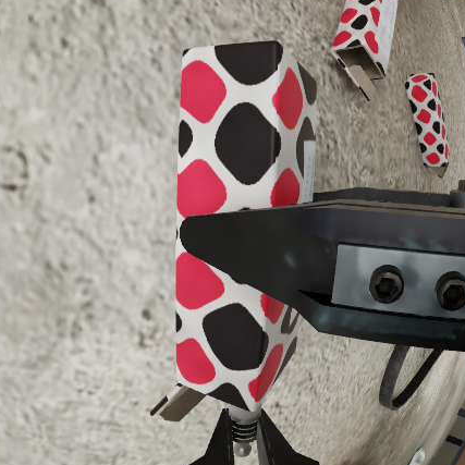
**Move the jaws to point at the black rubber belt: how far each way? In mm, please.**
right: 184 millimetres; down: 172 millimetres

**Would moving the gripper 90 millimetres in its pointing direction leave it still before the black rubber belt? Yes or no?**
yes

